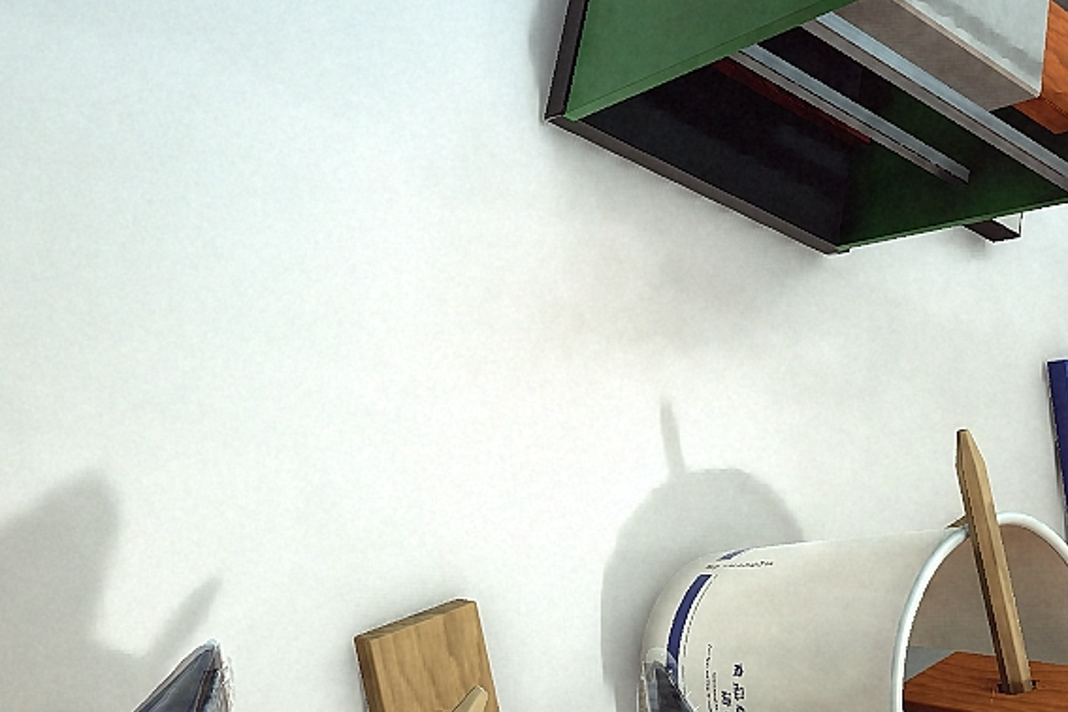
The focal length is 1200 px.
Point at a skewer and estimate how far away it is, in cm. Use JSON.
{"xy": [982, 530], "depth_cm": 22.7}
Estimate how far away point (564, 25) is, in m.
0.293
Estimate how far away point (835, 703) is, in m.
0.230
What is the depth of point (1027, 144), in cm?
26.0
